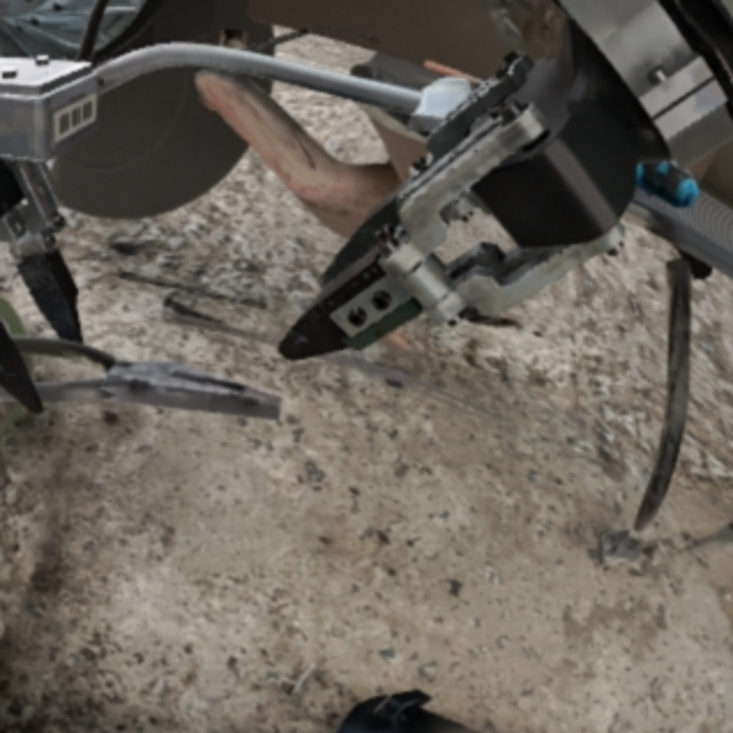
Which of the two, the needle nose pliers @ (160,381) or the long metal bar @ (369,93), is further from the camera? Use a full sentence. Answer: Between the needle nose pliers @ (160,381) and the long metal bar @ (369,93), the more distant from the lens is the long metal bar.
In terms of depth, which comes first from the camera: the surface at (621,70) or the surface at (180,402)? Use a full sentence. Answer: Looking at the surface at (621,70) and the surface at (180,402), what sits nearer the lens is the surface at (621,70).
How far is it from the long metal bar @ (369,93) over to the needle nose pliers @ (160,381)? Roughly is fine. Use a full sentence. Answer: In the real scene, the long metal bar @ (369,93) and the needle nose pliers @ (160,381) are separated by 7 inches, point to point.
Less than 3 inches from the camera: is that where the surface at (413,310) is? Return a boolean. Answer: false
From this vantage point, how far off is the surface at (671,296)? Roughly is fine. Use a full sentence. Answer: From where the picture was taken, the surface at (671,296) is about 14 inches away.
